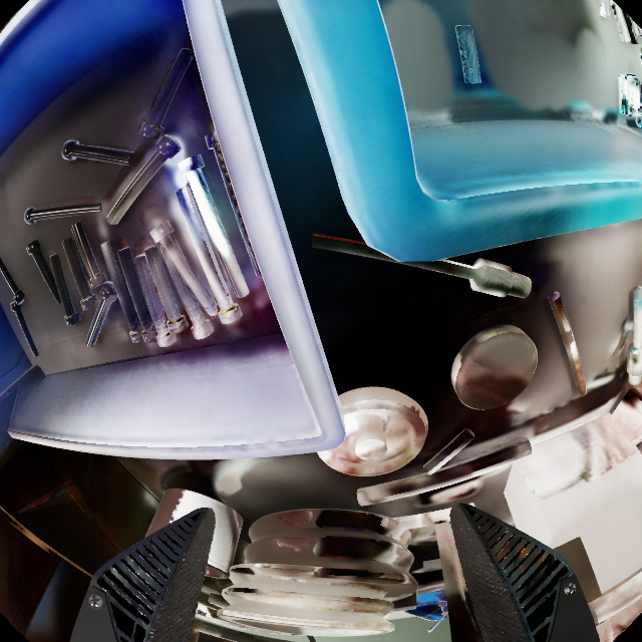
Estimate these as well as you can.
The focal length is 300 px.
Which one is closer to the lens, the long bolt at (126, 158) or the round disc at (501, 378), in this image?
long bolt
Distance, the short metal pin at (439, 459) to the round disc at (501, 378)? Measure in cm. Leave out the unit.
8.1
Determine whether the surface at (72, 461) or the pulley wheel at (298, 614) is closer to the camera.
pulley wheel at (298, 614)
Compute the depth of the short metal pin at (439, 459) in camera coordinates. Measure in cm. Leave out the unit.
19.0
